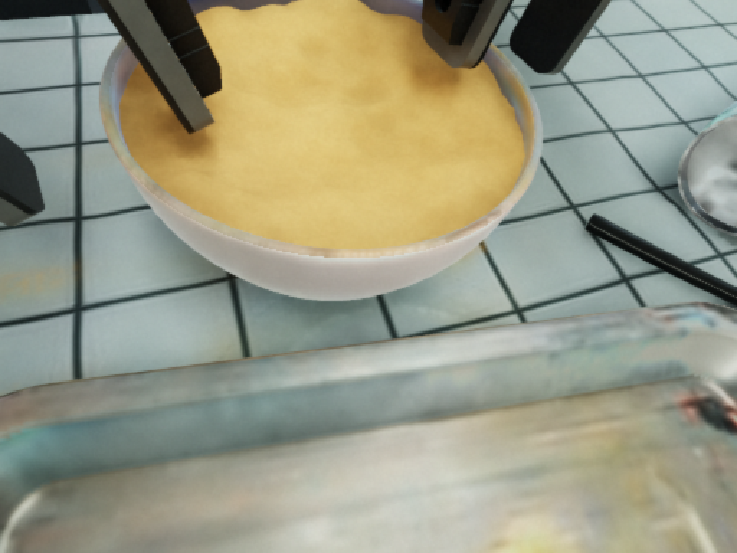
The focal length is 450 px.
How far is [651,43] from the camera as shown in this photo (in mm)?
269

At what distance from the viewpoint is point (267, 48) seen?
144mm

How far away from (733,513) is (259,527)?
131 mm

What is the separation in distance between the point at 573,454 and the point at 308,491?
77mm

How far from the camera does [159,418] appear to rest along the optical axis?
11.2 cm

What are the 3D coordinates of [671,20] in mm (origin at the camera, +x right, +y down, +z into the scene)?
(195, -164, 288)

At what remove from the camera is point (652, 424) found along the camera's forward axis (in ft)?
0.454

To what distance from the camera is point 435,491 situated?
12.1 centimetres

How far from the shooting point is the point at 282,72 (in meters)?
0.142

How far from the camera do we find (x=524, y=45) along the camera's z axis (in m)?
0.157

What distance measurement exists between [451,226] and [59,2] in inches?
15.29

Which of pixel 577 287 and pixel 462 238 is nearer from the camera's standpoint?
pixel 462 238

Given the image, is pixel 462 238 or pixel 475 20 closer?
pixel 462 238

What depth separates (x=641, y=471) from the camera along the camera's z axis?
130 millimetres

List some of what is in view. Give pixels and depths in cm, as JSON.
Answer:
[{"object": "black spoon", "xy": [603, 231], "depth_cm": 17.8}]

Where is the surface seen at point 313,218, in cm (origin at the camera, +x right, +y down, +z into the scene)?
(-1.4, -1.4, 11.0)

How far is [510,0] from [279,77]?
70 millimetres

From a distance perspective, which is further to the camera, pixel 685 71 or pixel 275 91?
pixel 685 71
